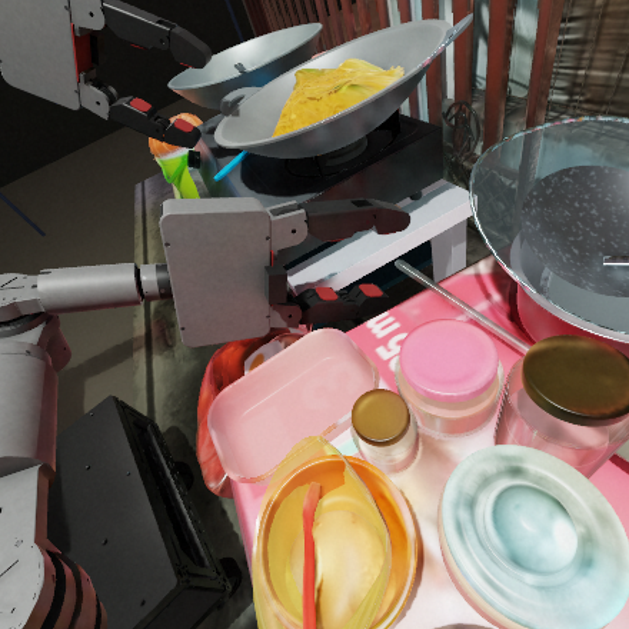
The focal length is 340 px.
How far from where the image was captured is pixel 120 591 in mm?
569

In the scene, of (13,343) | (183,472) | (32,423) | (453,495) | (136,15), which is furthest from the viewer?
(183,472)

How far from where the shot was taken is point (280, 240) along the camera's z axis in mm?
395

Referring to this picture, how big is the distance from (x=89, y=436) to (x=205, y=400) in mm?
518

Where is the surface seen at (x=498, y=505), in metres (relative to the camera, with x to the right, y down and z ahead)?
(0.112, 0.117, 0.207)

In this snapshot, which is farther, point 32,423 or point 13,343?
point 13,343

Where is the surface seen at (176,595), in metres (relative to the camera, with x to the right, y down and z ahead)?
(-0.229, 0.464, 0.562)

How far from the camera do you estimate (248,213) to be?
1.186ft

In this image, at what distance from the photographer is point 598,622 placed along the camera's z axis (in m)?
0.171

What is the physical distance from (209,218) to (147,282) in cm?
10.0

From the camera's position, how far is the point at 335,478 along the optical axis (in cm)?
33.2

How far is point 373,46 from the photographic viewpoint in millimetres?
618

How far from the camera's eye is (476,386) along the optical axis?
286 millimetres

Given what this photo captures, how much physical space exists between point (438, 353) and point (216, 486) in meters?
0.301

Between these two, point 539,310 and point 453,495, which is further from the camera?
point 539,310

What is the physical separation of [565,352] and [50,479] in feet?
1.284

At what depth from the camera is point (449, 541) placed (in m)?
0.210
